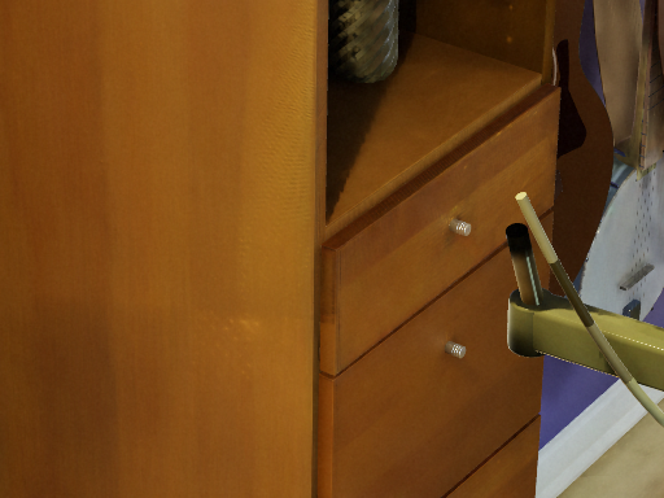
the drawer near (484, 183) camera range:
231 centimetres
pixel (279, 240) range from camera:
215 centimetres
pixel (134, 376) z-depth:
233 centimetres
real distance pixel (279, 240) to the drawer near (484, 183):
24 centimetres
